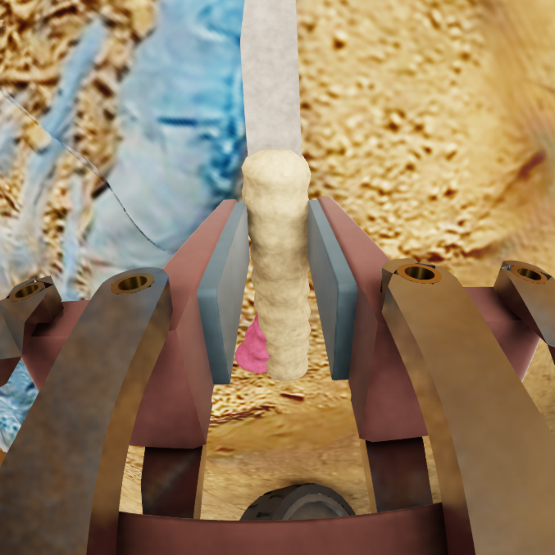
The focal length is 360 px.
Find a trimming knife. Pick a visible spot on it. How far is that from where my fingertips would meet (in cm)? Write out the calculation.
Where the fingertips would meet: at (277, 232), depth ≈ 10.7 cm
Trimming knife: at (280, 298), depth ≈ 12.0 cm
Ahead = object depth − fingertip depth = 12.0 − 10.7 = 1.3 cm
Right of the fingertips ≈ 0.0 cm
Down from the fingertips ≈ 2.0 cm
Distance = √(ahead² + right² + down²) = √(1.3² + 0.0² + 2.0²) = 2.4 cm
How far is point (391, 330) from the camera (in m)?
0.039
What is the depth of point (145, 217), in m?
0.137
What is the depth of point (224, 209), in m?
0.092
